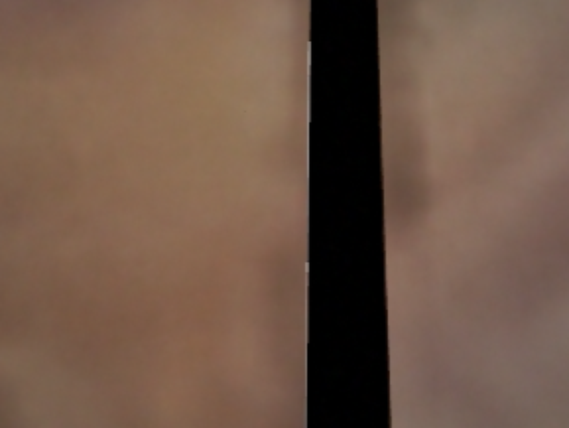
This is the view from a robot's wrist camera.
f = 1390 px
Operator: Camera-to-point (284,235) range? Measure in millimeters. Just the number.
Robot: 64
Operator: Find the depth of point (339,401). Measure in millimeters. Just the number.
Robot: 62
Operator: distance point (544,170) and point (532,14)
Measure in millimeters. Just the number.
Robot: 10
Operator: How far back from the lens is point (152,38)? Measure in millimeters. Just the number.
Robot: 72
Operator: Tell me how far into the scene point (532,14) sits, measured from the camera. Measure in millimeters. Just the number.
Robot: 72
